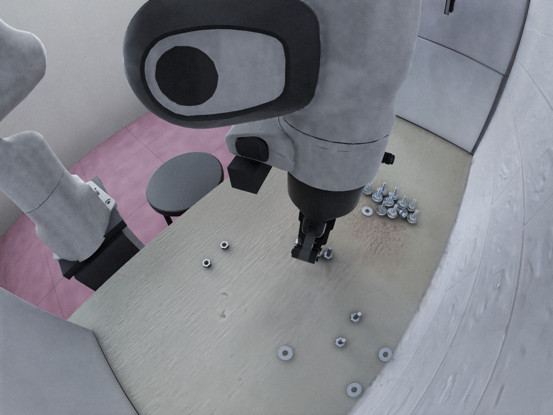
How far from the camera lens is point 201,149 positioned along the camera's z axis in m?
1.704

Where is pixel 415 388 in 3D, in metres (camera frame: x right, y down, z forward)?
(0.121, 0.158, 0.149)

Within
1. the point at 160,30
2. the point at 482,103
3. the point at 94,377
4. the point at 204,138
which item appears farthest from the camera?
the point at 204,138

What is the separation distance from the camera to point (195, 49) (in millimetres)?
87

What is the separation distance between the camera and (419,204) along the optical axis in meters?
0.401

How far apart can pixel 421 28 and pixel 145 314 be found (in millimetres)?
796

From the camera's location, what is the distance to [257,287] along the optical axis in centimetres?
33.2

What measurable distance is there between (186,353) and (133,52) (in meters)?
0.334

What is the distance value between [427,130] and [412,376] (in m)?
0.582

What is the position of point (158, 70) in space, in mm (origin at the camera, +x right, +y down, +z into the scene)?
(-56, -65, 95)

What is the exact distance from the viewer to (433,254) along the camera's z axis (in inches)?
13.36

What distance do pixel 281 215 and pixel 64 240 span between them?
0.392 m

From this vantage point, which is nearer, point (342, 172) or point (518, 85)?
point (342, 172)

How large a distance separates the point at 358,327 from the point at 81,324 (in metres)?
0.440

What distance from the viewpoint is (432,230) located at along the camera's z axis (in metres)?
0.366

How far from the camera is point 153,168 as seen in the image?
162.7 centimetres

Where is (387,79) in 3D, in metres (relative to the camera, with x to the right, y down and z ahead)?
(0.059, -0.068, 0.109)

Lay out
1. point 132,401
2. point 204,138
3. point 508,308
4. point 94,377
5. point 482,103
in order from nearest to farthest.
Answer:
point 508,308 < point 94,377 < point 132,401 < point 482,103 < point 204,138

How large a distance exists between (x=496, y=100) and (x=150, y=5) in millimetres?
660

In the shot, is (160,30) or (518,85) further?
(518,85)

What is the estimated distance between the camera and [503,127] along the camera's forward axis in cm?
29.4

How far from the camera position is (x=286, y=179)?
1.490ft

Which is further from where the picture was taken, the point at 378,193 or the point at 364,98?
the point at 378,193
